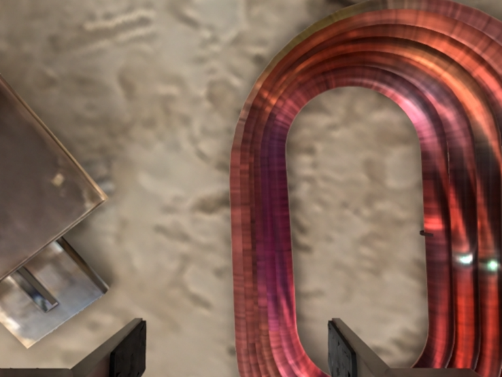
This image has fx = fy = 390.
Determine the axial distance between the fingertips and pixel [14, 242]. A rough figure will do.
6 cm
How much space is there between your fingertips and pixel [481, 58]? A rough figure will do.
21 cm
What distance separates pixel [468, 200] from the camera? A rough figure will do.
23 cm
